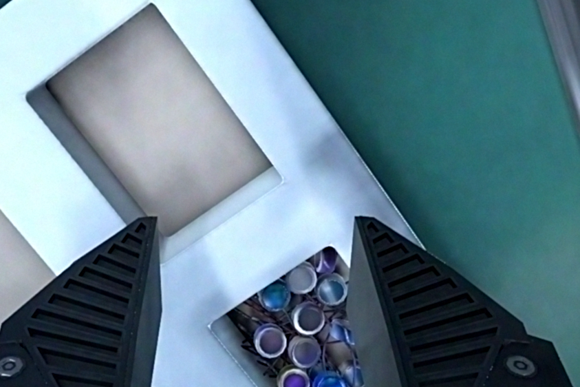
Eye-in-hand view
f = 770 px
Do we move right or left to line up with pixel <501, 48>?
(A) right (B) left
A
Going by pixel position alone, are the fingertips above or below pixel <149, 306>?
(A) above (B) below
A
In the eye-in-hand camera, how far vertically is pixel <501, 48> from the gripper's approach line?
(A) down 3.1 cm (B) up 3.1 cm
B
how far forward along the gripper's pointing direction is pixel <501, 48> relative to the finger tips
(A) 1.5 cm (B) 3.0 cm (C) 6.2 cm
C
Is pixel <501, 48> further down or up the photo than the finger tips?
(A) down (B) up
B
